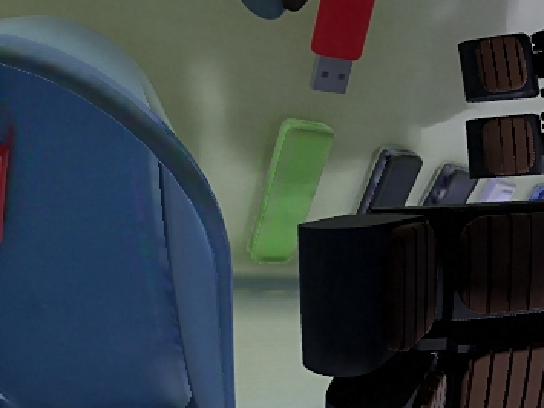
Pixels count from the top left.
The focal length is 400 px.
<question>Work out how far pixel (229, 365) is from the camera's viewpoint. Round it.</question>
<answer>4 in</answer>
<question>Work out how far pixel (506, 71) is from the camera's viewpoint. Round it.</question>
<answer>4 in</answer>
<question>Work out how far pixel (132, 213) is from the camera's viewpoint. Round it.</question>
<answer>6 in</answer>
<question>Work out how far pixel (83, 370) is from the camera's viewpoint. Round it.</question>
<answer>7 in</answer>
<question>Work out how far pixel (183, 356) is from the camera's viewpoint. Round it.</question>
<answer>8 in</answer>
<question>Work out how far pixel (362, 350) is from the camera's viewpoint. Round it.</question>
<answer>2 in</answer>
